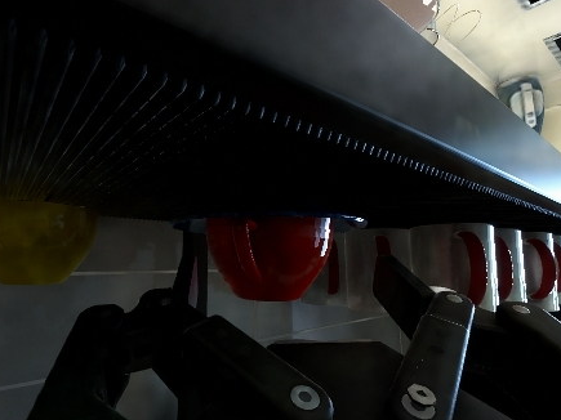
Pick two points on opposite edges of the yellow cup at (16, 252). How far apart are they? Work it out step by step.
Physical size ≈ 6.4 cm
Endpoints: (16, 200), (16, 284)
Size in pixels = 284 - 200 = 84 px
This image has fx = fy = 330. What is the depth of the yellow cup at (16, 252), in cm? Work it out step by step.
Depth = focal length * physical size / size in pixels = 330 * 6.4 / 84 = 25.1 cm
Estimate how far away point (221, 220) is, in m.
0.218
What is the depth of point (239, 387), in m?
0.077
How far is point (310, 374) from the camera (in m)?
0.085
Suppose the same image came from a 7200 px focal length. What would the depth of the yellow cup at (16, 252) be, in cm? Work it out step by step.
Depth = focal length * physical size / size in pixels = 7200 * 6.4 / 84 = 548.6 cm
